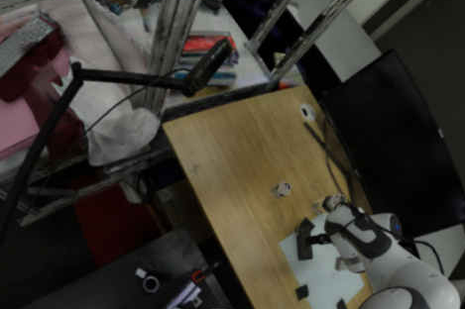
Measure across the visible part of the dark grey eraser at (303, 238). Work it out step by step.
Real size ≈ 12.8 cm
Edges: (302, 225), (305, 260)
Size in the image = √((305 - 302)² + (260 - 225)²) = 35 px
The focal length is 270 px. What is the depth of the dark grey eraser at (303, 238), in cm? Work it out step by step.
Distance = focal length · real size / size in the image = 270 · 12.8 / 35 = 98.7 cm
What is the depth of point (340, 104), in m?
1.050
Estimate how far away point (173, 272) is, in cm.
85.5
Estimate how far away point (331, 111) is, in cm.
109.4
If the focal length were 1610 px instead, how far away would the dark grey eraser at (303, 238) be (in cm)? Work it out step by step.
Distance = focal length · real size / size in the image = 1610 · 12.8 / 35 = 588.8 cm
